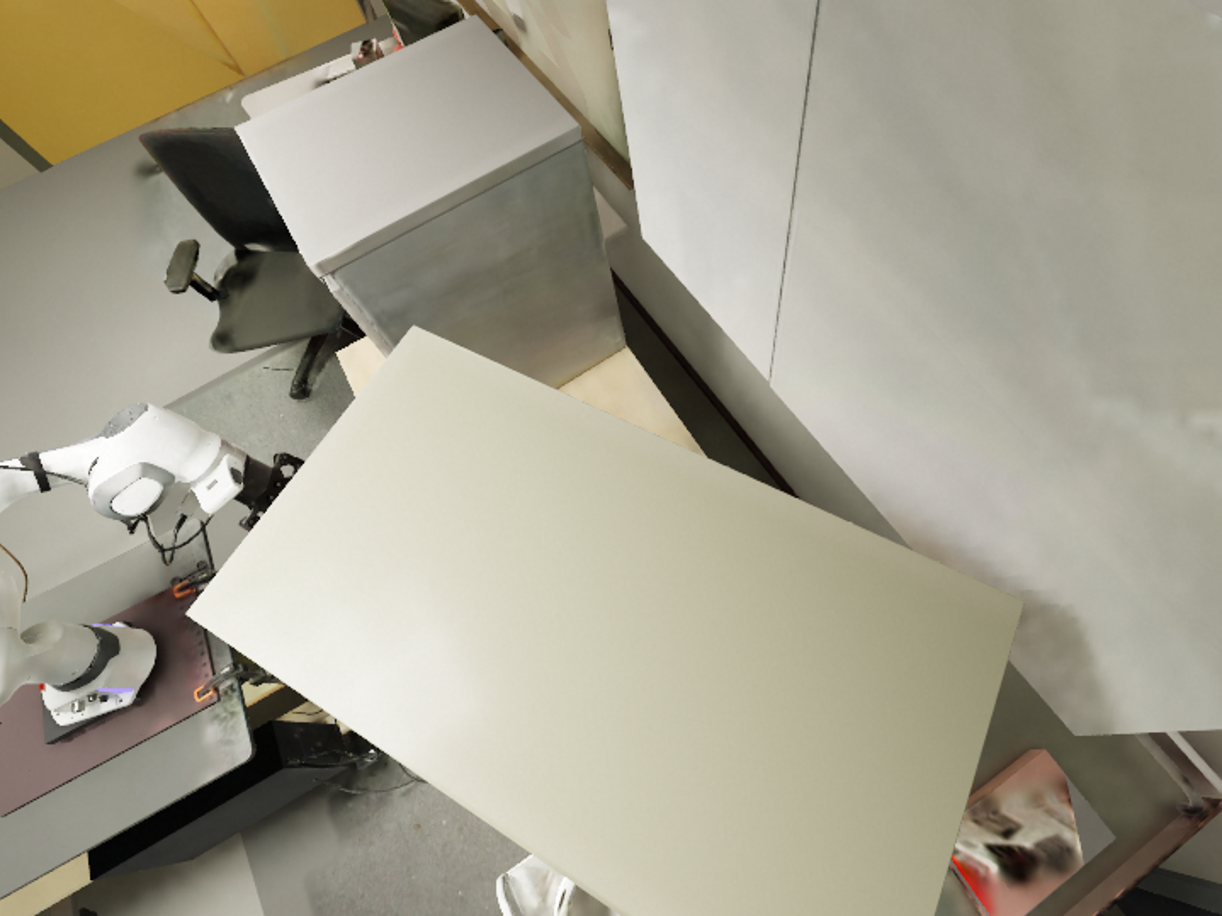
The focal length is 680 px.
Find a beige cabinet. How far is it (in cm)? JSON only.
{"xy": [695, 760], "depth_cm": 58.0}
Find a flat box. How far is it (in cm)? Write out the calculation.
Position in the image: (1025, 814)
Endpoints: (962, 885), (1078, 791)
Apparent span = √((1078 − 962)² + (885 − 791)²) = 149 px
Actual span ≈ 25.3 cm
Depth = focal length × actual span / apparent span = 680 × 25.3 / 149 = 115.5 cm
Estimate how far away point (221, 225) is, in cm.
243.5
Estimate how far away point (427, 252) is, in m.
1.108
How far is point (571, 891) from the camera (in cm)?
118.2
